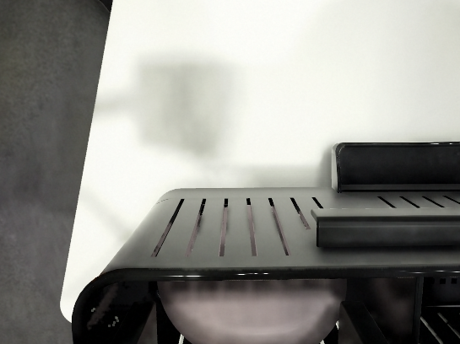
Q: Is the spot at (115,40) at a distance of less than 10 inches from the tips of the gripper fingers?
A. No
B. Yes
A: B
